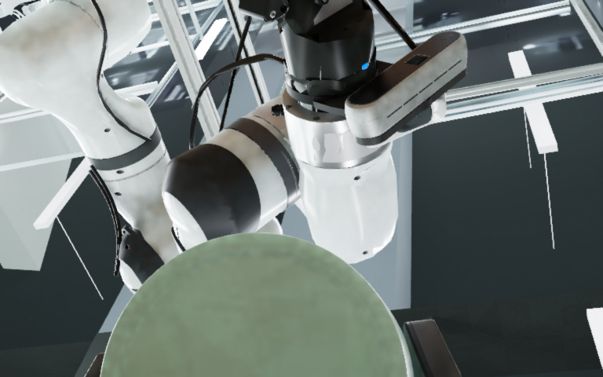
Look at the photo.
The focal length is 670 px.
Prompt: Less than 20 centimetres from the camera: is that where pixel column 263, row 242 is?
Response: Yes

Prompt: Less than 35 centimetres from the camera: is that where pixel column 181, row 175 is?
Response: No

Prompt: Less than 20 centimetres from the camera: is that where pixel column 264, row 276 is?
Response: Yes

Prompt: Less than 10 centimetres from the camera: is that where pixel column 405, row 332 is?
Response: No

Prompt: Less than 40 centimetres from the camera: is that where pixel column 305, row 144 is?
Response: No

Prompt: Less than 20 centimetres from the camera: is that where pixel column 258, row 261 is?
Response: Yes

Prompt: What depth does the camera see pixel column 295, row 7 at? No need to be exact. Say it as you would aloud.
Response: Forty-seven centimetres

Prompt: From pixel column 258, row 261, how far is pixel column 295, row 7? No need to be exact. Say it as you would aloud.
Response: Thirty-seven centimetres

